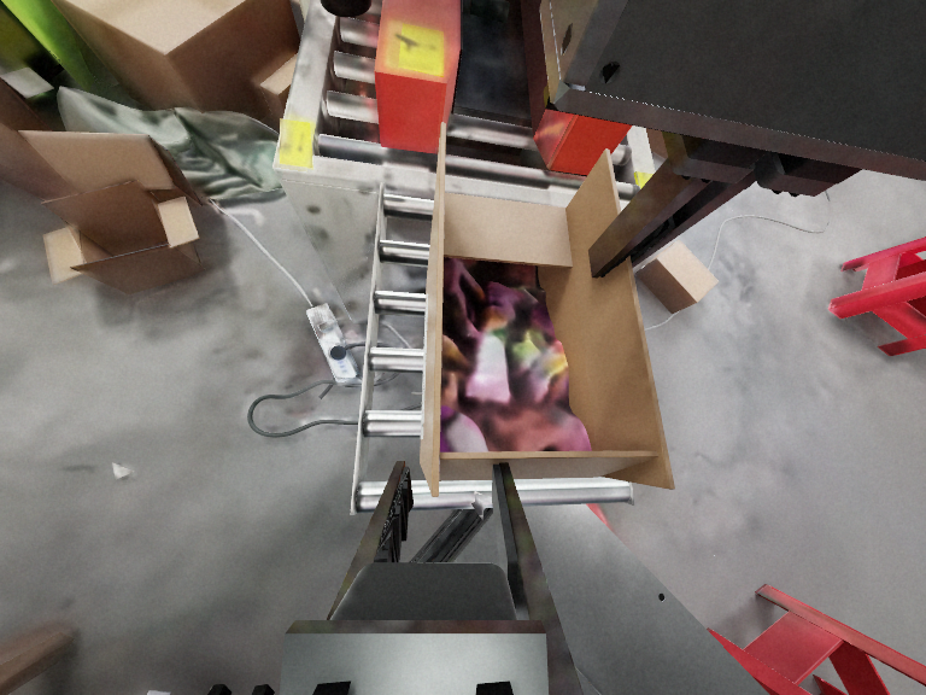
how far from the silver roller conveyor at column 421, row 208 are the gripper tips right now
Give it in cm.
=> 33.7
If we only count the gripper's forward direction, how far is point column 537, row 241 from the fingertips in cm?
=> 11.8
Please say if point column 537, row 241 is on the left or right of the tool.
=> right
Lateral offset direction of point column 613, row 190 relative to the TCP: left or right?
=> right
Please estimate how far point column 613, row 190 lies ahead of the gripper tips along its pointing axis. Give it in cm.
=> 8.0
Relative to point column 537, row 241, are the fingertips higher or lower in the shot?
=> lower
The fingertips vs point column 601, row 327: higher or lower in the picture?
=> lower
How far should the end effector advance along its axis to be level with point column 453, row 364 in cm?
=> 9.1
